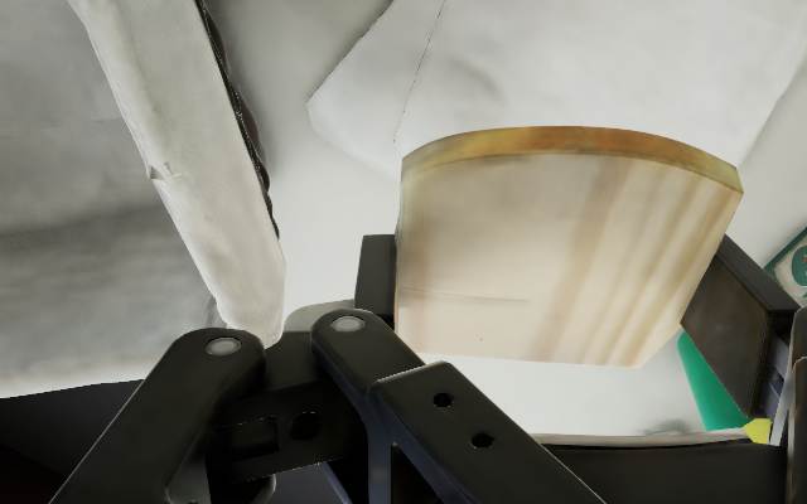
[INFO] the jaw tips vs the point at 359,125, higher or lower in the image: lower
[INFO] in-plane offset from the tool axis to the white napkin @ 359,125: left 4 centimetres, up 0 centimetres
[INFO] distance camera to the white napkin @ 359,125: 28 centimetres
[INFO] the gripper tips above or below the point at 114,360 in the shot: above
